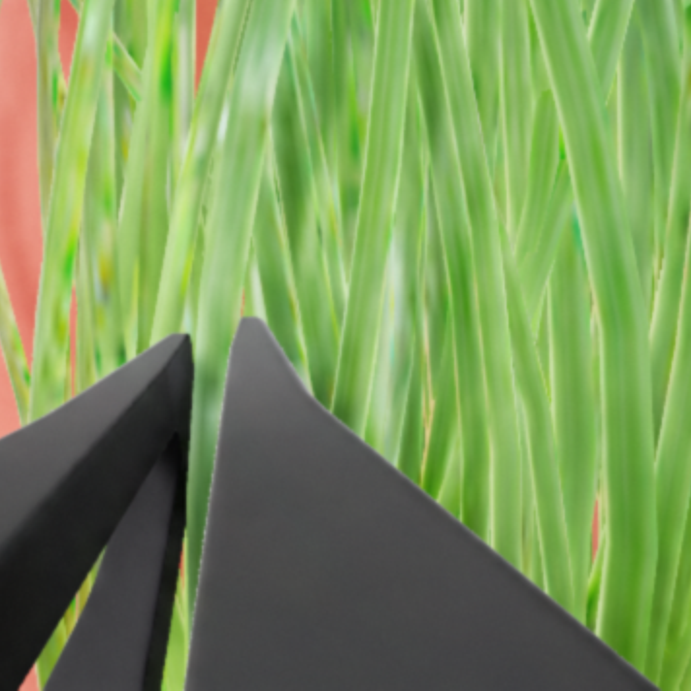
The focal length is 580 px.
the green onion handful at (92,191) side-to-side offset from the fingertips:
left by 23 millimeters
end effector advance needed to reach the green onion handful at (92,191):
25 millimeters
